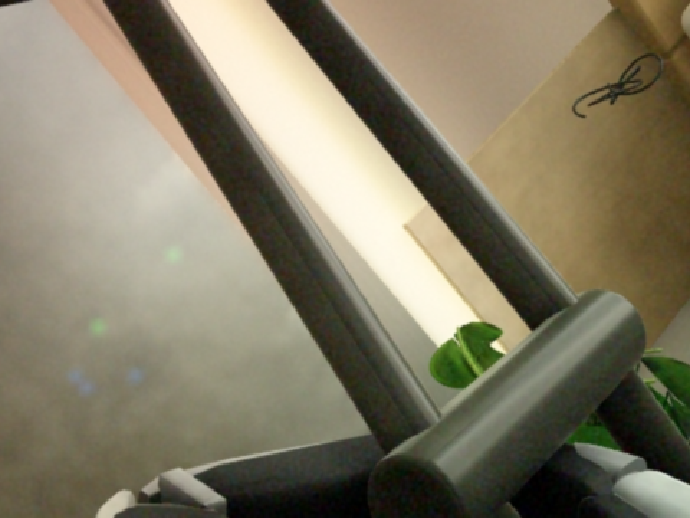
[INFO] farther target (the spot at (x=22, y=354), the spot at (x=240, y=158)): the spot at (x=22, y=354)
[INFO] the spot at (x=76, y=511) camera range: 778 mm
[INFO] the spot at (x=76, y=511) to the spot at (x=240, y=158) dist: 670 mm
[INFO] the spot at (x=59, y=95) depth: 795 mm
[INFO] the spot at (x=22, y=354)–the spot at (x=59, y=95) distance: 195 mm
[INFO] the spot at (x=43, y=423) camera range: 773 mm
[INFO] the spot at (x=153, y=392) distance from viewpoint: 808 mm
